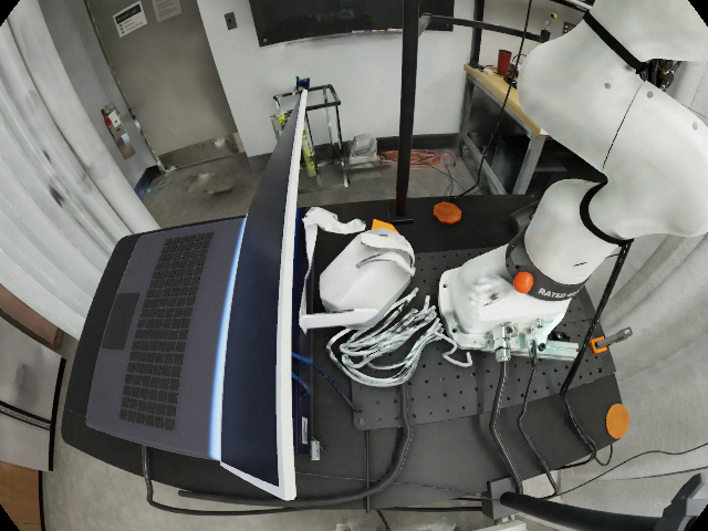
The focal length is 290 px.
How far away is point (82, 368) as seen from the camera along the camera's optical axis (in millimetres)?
366

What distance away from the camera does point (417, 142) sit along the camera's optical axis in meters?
2.142

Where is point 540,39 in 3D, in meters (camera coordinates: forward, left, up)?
(0.406, -0.399, 0.484)

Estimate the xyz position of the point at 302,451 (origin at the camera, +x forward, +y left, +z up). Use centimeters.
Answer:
(31.9, 6.6, -23.7)

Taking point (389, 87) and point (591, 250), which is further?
point (389, 87)

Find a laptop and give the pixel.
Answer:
(221,324)

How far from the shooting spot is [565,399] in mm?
340

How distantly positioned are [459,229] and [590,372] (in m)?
0.397

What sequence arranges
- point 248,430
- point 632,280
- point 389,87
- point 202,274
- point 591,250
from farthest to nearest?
point 389,87 → point 632,280 → point 202,274 → point 591,250 → point 248,430

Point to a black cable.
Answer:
[512,470]

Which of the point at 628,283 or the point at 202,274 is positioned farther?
the point at 628,283

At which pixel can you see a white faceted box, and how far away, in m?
(352, 302), 0.409 m

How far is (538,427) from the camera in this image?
14.08 inches

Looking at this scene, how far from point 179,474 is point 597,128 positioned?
27.97 inches

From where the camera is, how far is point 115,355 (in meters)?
0.353

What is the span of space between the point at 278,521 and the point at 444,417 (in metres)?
1.092

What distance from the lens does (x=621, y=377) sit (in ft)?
2.336

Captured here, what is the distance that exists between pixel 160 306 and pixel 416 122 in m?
2.118

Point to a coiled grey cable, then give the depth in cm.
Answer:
[398, 337], 43.3 cm

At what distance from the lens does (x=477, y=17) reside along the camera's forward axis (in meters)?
1.215

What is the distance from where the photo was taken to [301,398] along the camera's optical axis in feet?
1.177

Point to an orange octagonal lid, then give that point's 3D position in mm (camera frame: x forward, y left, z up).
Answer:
(447, 210), at (629, -210, 123)
